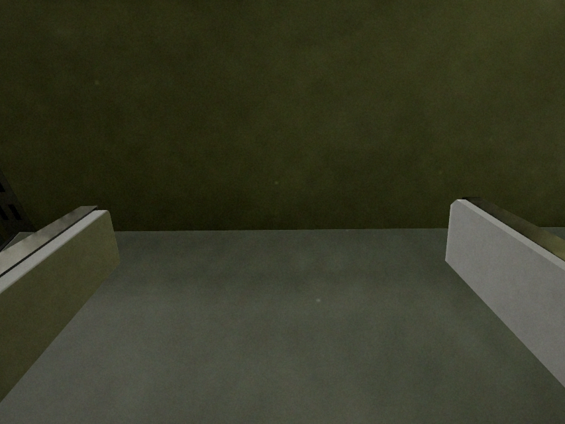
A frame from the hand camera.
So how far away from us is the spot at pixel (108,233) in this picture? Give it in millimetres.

76 mm

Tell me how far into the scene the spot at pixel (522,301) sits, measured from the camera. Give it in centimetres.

5.6 cm

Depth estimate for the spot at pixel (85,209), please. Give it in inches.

3.0 in

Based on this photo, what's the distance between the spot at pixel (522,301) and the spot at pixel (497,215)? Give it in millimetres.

19 mm

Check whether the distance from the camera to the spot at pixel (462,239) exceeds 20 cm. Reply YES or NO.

NO

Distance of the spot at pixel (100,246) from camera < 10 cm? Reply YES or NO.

YES

